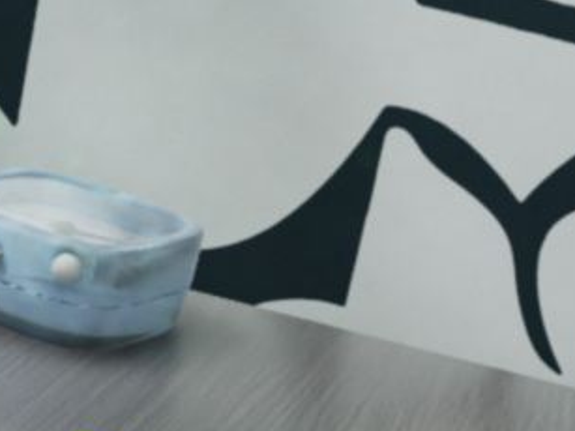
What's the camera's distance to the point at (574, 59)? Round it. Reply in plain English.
The point at (574, 59) sits about 0.73 m away.

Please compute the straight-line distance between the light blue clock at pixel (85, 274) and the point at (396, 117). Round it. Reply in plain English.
The distance is about 0.21 m.

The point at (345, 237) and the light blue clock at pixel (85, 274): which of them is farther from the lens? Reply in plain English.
I'd go with the point at (345, 237).

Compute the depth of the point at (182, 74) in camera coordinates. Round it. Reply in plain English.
0.77 m, roughly.

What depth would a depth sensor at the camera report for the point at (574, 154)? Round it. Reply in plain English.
Somewhere near 0.74 m.

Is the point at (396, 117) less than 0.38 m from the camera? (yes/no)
No

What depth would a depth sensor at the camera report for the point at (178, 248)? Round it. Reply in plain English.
Close to 0.63 m.

